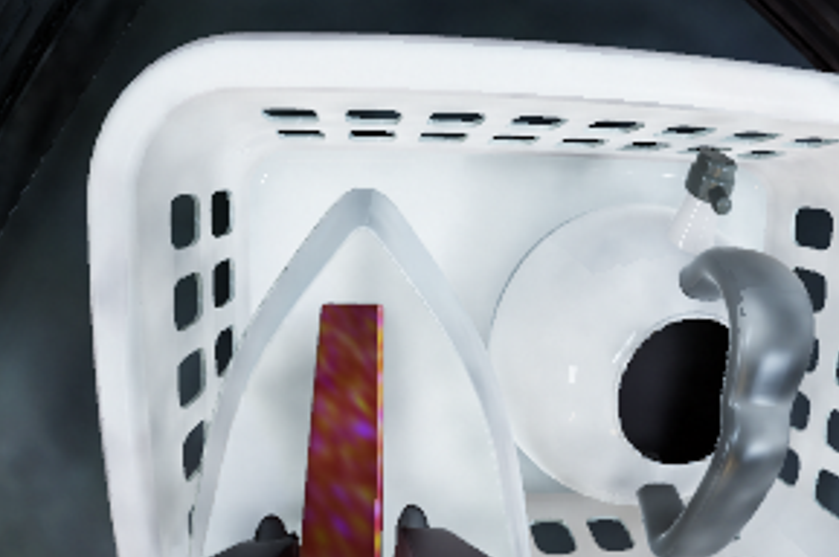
Quick check: fingertips to the rounded handled container, along the approach axis, how far? Round it.

18 cm

Give the horizontal offset in the image from the fingertips to the rounded handled container. Round it.

12 cm right

